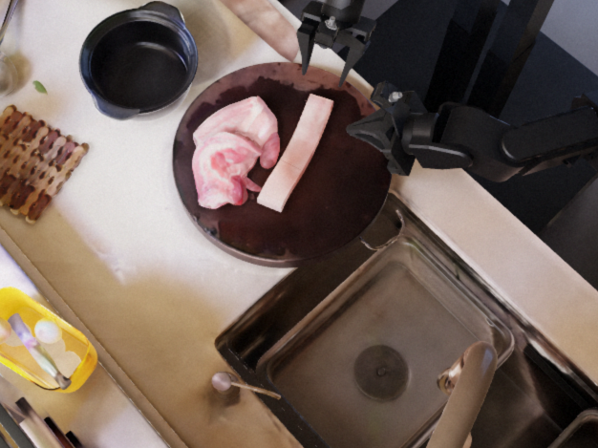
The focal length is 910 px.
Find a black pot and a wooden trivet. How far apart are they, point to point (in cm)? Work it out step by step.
Black pot: at (138, 75), depth ≈ 146.5 cm
Wooden trivet: at (13, 147), depth ≈ 141.7 cm
Gap across the image ≈ 22.2 cm
Depth gap = 146.5 − 141.7 = 4.8 cm
Distance = √(gap across the image² + depth gap²) = √(22.2² + 4.8²) = 22.7 cm
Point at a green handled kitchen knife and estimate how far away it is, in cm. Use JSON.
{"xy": [261, 11], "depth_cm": 151.5}
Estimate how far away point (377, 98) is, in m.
1.165
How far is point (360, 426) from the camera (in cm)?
139.4
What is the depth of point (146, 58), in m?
1.477
